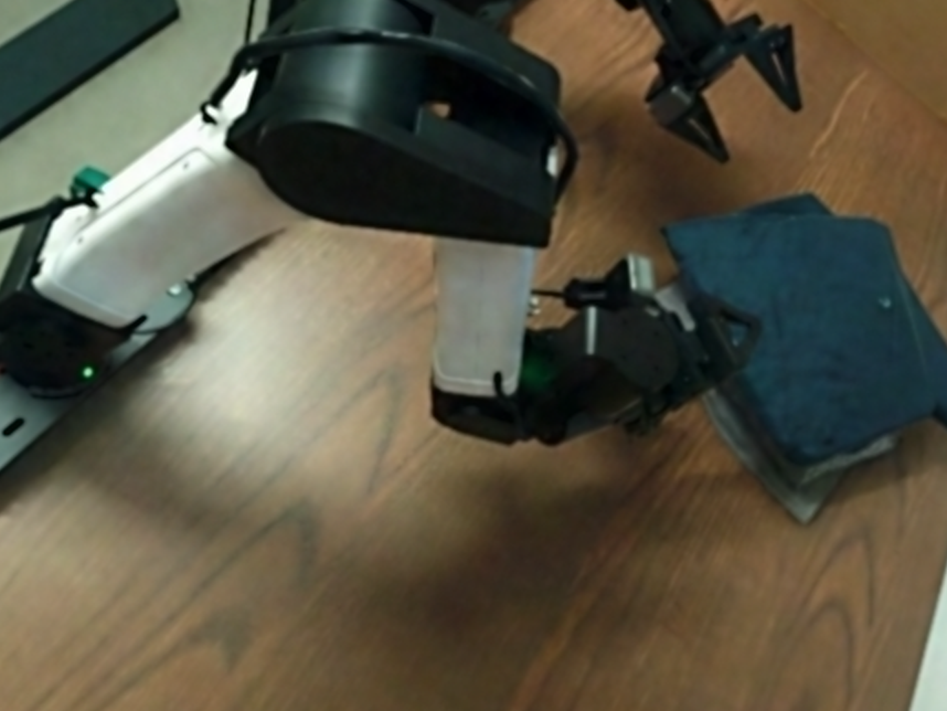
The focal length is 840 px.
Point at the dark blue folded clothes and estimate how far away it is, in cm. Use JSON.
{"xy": [838, 278], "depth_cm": 85.1}
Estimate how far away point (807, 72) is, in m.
1.151
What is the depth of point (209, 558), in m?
0.604
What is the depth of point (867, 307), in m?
0.855
